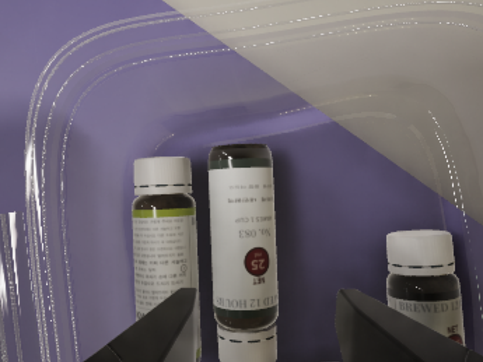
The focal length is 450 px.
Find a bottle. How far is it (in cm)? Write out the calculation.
Pixel: (242, 267)
Edge pixels: (239, 144), (246, 330)
Size in pixels = √((246 − 239)² + (330 − 144)²) = 186 px
True size ≈ 6.5 cm
Depth = focal length × true size ÷ size in pixels = 450 × 6.5 ÷ 186 = 15.7 cm
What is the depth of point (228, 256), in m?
0.159
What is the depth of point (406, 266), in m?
0.155
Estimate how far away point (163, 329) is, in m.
0.081
